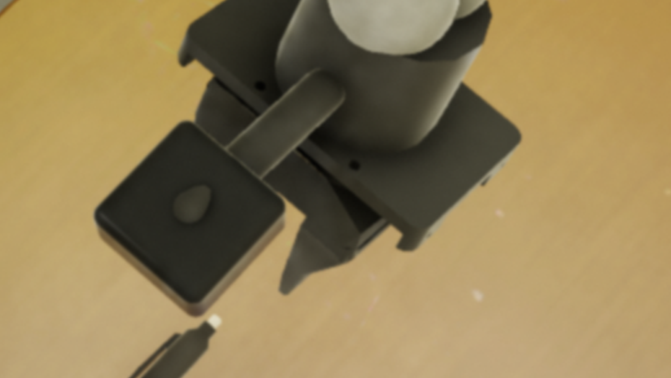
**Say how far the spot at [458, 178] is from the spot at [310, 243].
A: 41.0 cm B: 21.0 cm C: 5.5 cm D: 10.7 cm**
C

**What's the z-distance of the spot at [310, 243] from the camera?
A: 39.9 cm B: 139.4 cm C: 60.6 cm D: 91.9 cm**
C

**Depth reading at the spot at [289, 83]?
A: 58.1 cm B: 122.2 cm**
A

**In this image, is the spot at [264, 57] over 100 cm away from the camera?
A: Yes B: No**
B

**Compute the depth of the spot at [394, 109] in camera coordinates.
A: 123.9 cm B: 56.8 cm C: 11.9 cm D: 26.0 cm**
B

